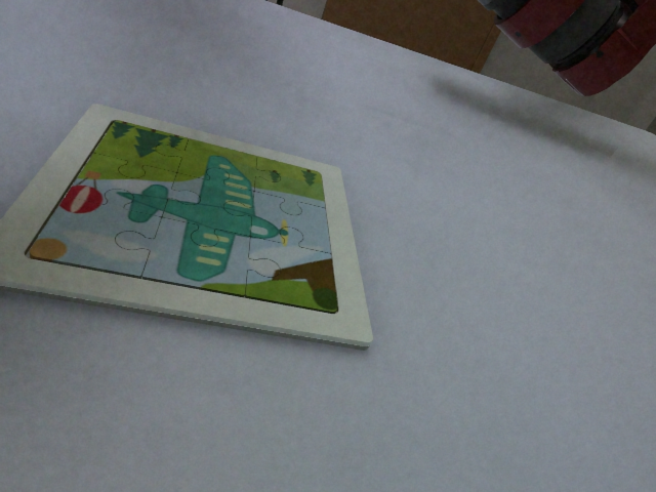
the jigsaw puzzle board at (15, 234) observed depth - 5.1 inches.
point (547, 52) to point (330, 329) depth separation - 8.7 inches.
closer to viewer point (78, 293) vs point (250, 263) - Point (78, 293).
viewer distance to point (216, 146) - 8.0 inches.
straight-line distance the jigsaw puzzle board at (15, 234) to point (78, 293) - 1.1 inches.
